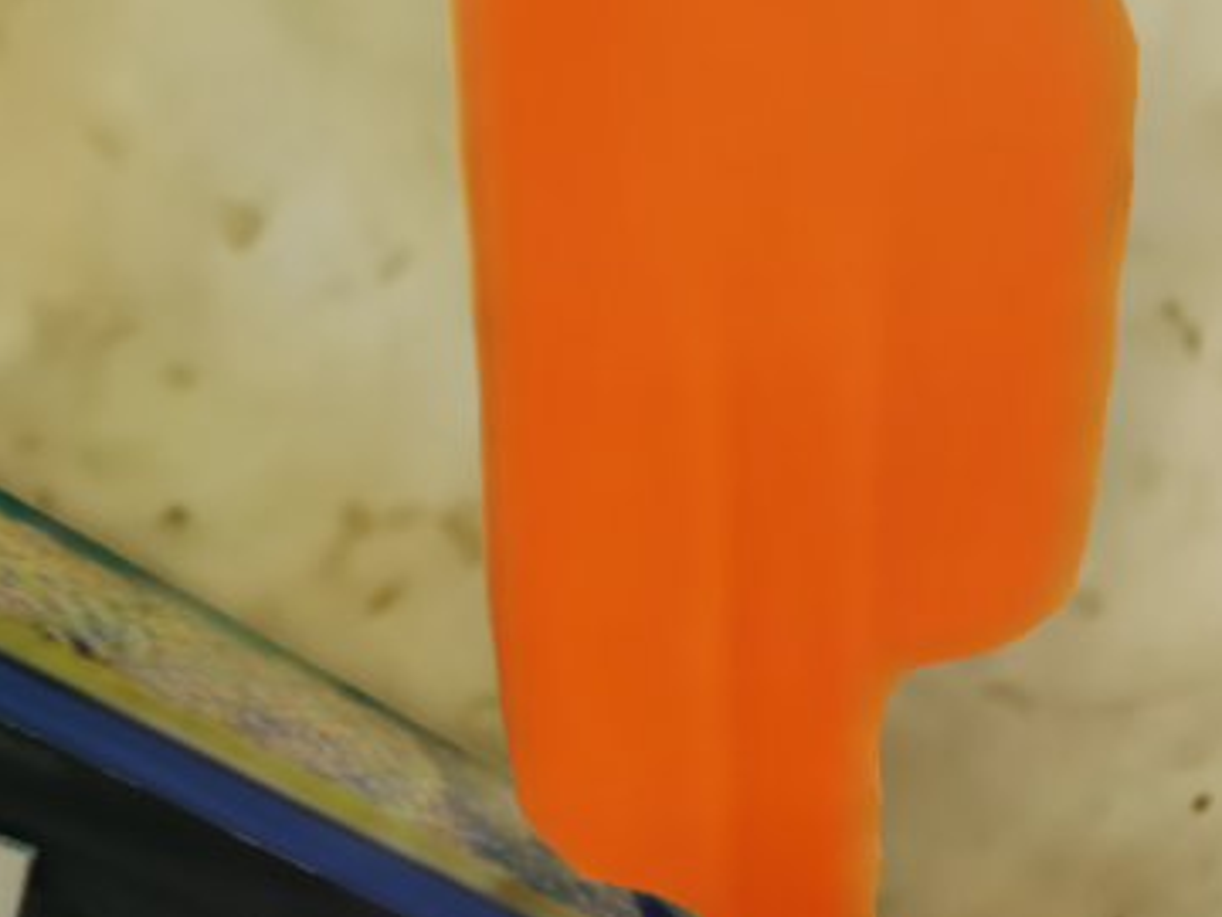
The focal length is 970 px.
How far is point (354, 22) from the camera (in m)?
0.142
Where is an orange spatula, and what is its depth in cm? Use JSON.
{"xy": [829, 164], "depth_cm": 7.4}
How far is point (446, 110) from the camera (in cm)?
14.6
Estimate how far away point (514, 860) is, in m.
0.158
